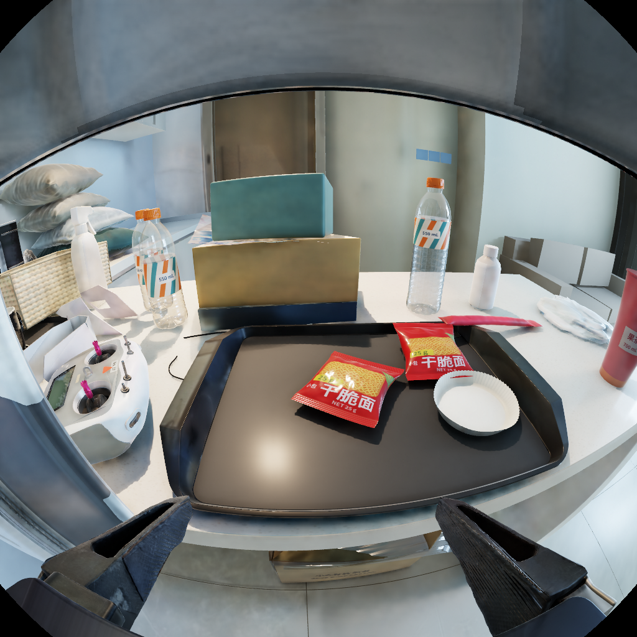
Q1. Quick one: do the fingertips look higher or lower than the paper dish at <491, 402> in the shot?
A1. lower

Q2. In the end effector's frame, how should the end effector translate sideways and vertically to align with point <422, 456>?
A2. right 9.8 centimeters; down 4.2 centimeters

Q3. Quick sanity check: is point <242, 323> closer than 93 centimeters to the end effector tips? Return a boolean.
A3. true

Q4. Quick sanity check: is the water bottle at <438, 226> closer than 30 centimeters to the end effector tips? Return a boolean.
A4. false

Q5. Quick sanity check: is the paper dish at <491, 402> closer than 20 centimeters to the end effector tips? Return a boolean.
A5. false

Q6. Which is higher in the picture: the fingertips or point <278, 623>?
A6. the fingertips

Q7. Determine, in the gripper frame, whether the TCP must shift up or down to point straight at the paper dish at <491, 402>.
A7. down

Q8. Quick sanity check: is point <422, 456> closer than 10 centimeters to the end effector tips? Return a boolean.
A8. false

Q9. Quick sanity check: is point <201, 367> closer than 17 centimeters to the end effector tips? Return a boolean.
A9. false

